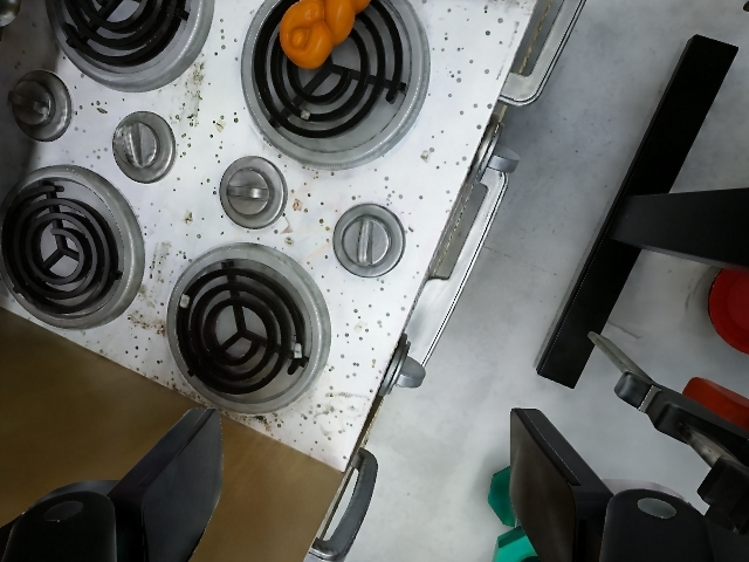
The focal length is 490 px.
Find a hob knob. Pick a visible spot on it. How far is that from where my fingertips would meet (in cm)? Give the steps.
Where the fingertips would meet: at (365, 439), depth: about 11.8 cm
Hob knob: at (369, 237), depth: about 34.0 cm
Ahead = object depth - fingertip depth = 34.0 - 11.8 = 22.2 cm
Right of the fingertips: about -0.2 cm
Down from the fingertips: about -6.8 cm
Total distance = sqrt(ahead^2 + right^2 + down^2) = sqrt(22.2^2 + (-0.2)^2 + (-6.8)^2) = 23.2 cm
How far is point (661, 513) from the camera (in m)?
0.064
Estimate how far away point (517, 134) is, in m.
0.861
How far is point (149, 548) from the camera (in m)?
0.075
